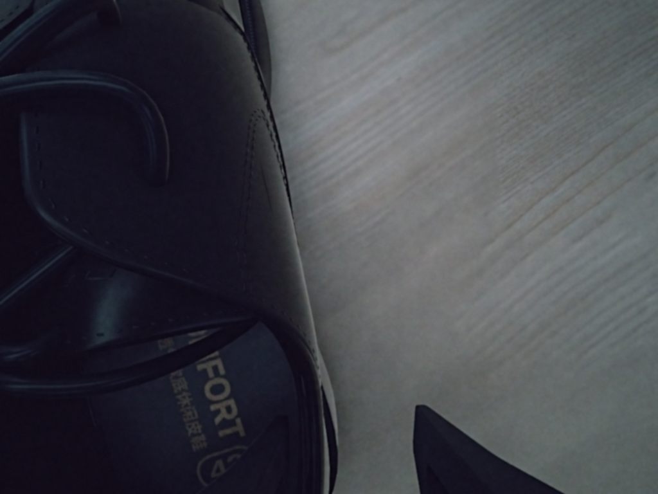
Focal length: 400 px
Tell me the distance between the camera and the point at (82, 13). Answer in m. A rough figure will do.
I'd say 0.07 m.
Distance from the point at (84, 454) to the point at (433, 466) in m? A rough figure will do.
0.10 m
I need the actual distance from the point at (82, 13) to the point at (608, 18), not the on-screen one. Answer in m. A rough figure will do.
roughly 0.19 m
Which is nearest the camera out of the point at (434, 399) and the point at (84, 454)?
The point at (84, 454).
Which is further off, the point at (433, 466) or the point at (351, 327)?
It's the point at (351, 327).
